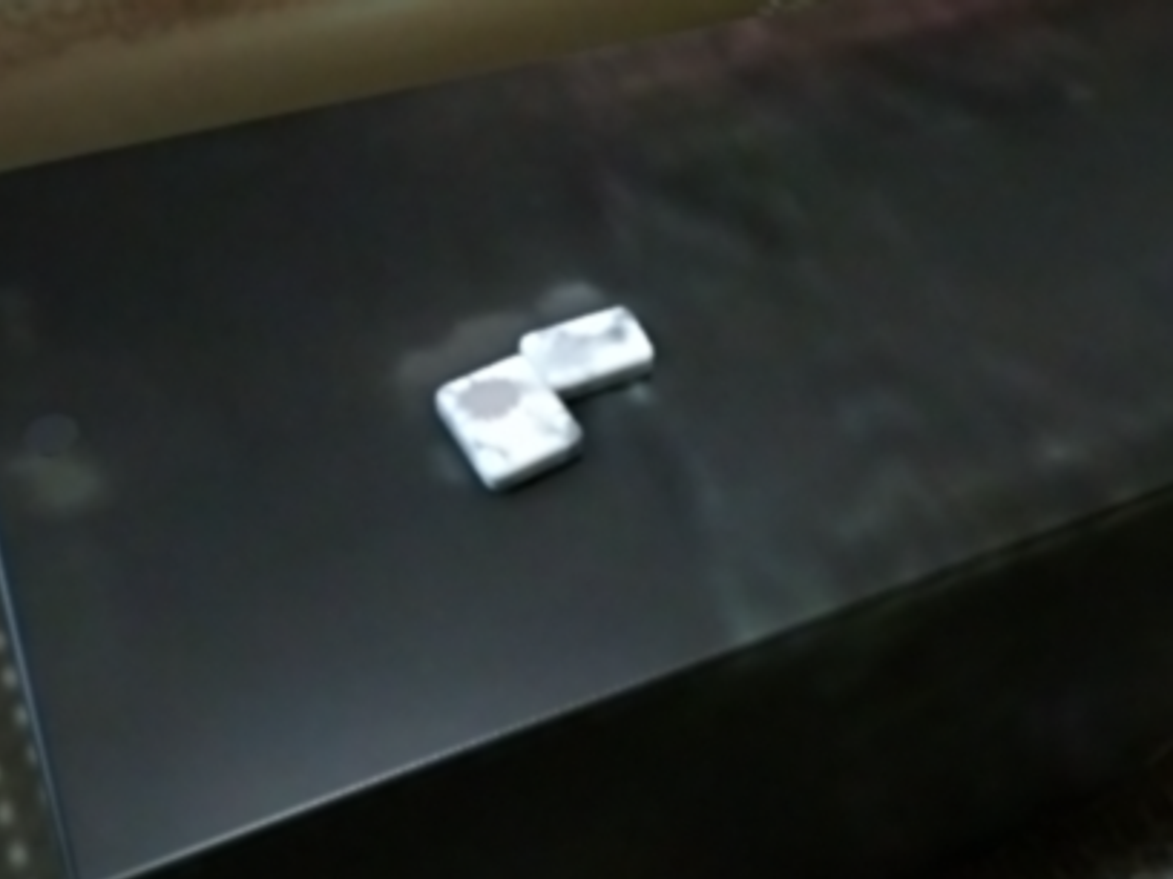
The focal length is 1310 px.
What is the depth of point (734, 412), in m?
0.399
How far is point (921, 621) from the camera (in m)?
0.404
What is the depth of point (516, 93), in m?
0.464
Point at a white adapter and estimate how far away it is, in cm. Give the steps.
Position in the image: (516, 429)
Edge pixels: (463, 449), (646, 336)
Span in pixels = √((646 - 463)² + (449 - 336)²) = 215 px
Actual span ≈ 6.6 cm
Depth = focal length · actual span / span in pixels = 1310 · 6.6 / 215 = 40.2 cm
